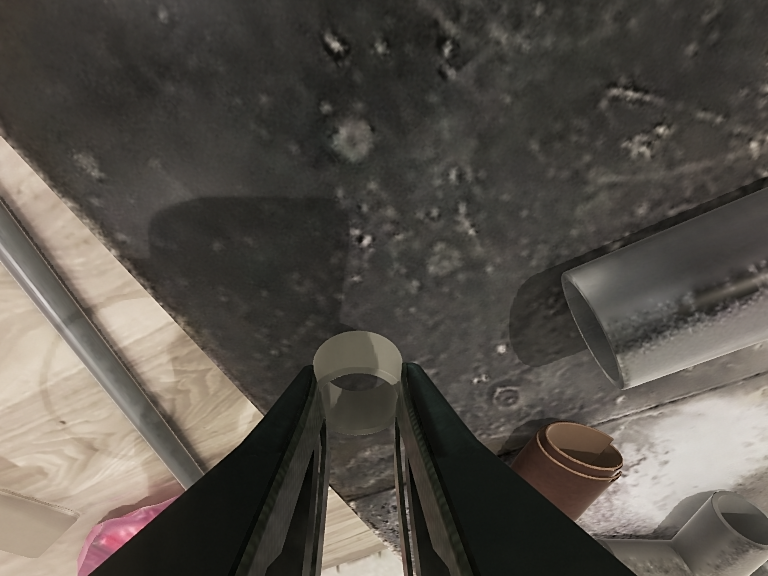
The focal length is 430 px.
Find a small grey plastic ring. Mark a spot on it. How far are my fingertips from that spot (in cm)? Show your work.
Where the fingertips would meet: pixel (358, 387), depth ≈ 10.1 cm
Small grey plastic ring: pixel (367, 347), depth ≈ 9.3 cm
Ahead = object depth - fingertip depth = 9.3 - 10.1 = -0.8 cm
Right of the fingertips ≈ 0.2 cm
Down from the fingertips ≈ -1.1 cm
Total distance = sqrt(ahead^2 + right^2 + down^2) = sqrt((-0.8)^2 + 0.2^2 + (-1.1)^2) = 1.4 cm
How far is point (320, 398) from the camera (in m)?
0.09
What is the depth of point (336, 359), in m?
0.09
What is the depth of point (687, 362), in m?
0.10
